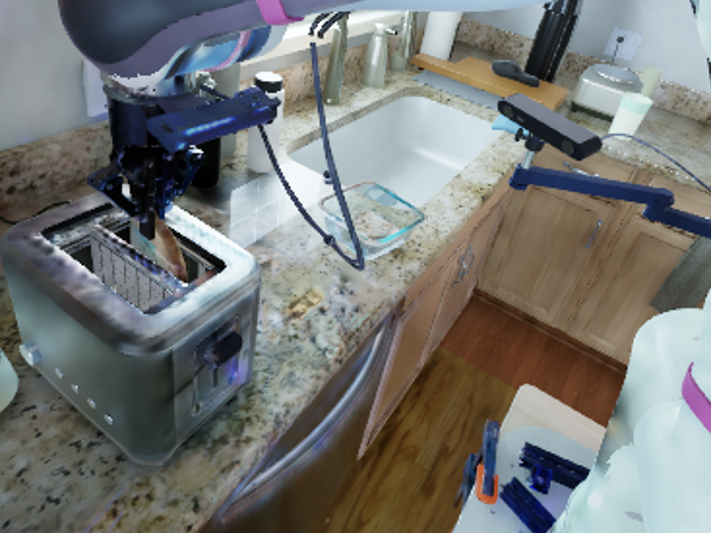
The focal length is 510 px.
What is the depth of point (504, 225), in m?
1.998
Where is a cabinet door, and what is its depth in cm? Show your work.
Position in the image: (541, 243)
Opposite edges: (501, 225), (585, 267)
Size in the image = √((585 - 501)² + (267 - 225)²) = 94 px
Real size ≈ 33.4 cm
Depth = focal length × real size / size in the image = 510 × 33.4 / 94 = 181.2 cm
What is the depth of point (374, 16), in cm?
168.8
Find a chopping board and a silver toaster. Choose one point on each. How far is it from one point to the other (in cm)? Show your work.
Chopping board: pixel (460, 70), depth ≈ 187.4 cm
Silver toaster: pixel (140, 380), depth ≈ 50.0 cm
Gap in the image plane ≈ 85.9 cm
Depth gap = 187.4 - 50.0 = 137.4 cm
Distance = √(gap in the image plane² + depth gap²) = √(85.9² + 137.4²) = 162.0 cm
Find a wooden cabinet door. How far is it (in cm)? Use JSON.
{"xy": [618, 295], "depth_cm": 186.9}
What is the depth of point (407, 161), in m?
1.826
